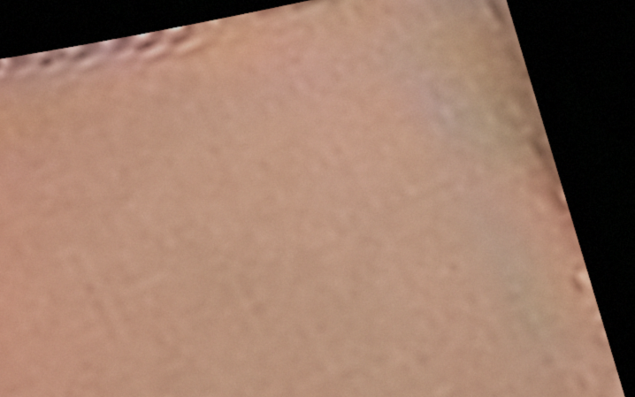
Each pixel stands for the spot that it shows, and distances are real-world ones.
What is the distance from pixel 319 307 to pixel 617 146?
81 mm

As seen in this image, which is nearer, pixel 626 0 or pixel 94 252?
pixel 94 252

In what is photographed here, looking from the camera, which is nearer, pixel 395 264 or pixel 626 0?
pixel 395 264

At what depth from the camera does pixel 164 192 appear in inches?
22.30

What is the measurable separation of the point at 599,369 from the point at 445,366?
0.108 feet

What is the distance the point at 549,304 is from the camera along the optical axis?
0.559 m

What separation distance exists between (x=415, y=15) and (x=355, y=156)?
0.125ft

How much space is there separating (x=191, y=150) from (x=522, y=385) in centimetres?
9.0

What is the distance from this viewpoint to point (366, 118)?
1.889ft

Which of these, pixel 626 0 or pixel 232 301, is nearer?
pixel 232 301

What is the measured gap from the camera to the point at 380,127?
1.886 feet

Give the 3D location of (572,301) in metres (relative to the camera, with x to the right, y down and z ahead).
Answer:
(0.055, 0.022, 0.560)

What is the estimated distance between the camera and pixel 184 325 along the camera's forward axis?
0.554m

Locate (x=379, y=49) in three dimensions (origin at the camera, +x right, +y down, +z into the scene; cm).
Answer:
(1.4, -3.4, 58.3)

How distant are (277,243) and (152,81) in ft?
0.157

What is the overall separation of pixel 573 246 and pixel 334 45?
0.233ft

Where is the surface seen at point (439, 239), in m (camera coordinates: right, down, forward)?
(0.027, 0.009, 0.564)

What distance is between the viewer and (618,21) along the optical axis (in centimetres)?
59.7

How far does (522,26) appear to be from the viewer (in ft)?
1.955

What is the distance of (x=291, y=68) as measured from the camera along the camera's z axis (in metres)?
0.580

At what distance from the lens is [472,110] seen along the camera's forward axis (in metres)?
0.577
